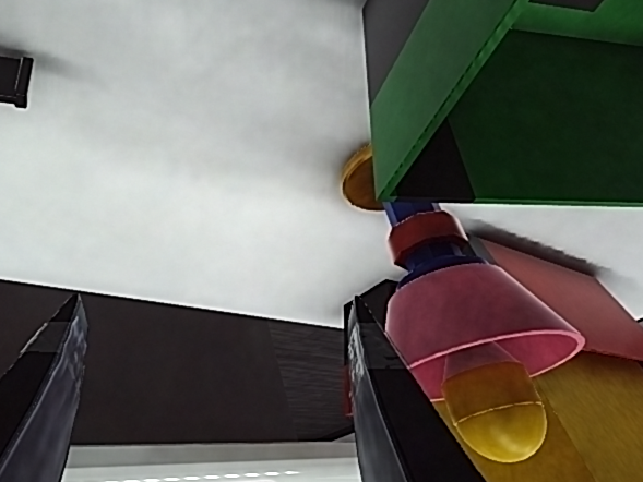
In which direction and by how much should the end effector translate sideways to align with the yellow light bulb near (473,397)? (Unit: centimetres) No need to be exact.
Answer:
right: 8 centimetres
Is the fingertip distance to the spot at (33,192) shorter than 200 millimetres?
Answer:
yes
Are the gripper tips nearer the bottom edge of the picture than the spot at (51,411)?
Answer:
no
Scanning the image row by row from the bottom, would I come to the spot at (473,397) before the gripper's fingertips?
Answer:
yes
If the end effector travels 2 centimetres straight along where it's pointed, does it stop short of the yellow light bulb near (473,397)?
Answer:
no
